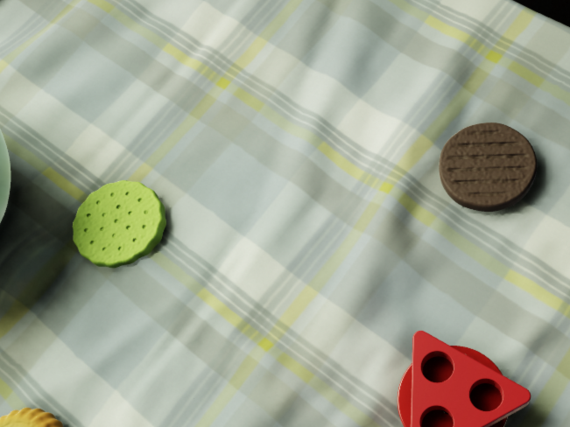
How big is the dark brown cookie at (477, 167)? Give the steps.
Physical span: about 4.4 cm
Edge pixels: (438, 167), (537, 167)
Span in pixels = 537 - 438 = 99 px
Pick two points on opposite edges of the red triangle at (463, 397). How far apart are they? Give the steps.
Physical span: about 4.5 cm
Edge pixels: (411, 397), (529, 399)
Span in pixels = sqrt((529 - 411)^2 + (399 - 397)^2) = 118 px
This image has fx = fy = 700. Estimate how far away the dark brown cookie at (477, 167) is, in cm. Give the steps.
Depth = focal length * physical span / span in pixels = 700 * 4.4 / 99 = 31.1 cm
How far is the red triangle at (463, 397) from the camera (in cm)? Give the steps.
Depth = focal length * physical span / span in pixels = 700 * 4.5 / 118 = 26.7 cm
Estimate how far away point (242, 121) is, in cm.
34.9
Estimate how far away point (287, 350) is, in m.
0.30
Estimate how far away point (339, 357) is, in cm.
29.7
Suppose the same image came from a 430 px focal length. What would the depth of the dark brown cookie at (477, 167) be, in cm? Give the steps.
Depth = focal length * physical span / span in pixels = 430 * 4.4 / 99 = 19.1 cm
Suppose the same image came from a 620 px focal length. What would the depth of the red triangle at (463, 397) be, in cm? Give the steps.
Depth = focal length * physical span / span in pixels = 620 * 4.5 / 118 = 23.6 cm
